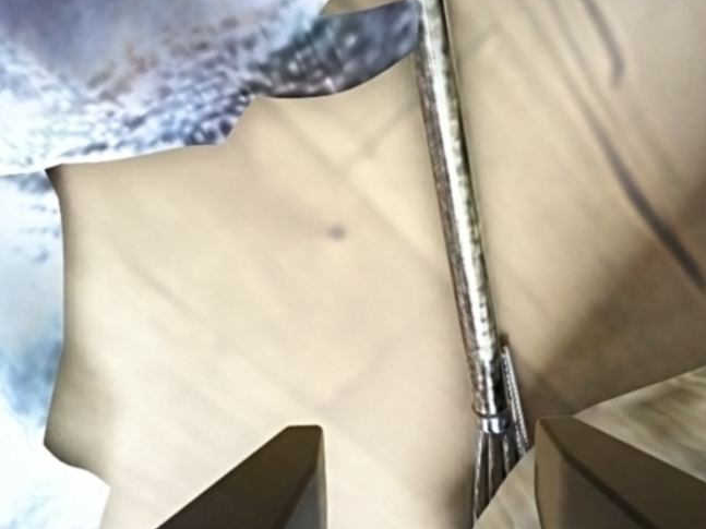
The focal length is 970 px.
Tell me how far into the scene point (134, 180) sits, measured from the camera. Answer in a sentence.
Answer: The z-distance from the camera to point (134, 180) is 14.5 cm.
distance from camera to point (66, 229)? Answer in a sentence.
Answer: Point (66, 229) is at a depth of 14.6 cm.
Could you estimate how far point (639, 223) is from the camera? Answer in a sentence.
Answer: The z-distance from the camera to point (639, 223) is 17.4 cm.
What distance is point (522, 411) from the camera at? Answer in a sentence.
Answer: The image puts point (522, 411) at a depth of 18.1 cm.
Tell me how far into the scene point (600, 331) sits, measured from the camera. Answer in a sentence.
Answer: The distance between the lens and point (600, 331) is 18.3 cm.
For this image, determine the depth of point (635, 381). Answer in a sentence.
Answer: Point (635, 381) sits 19.1 cm from the camera.
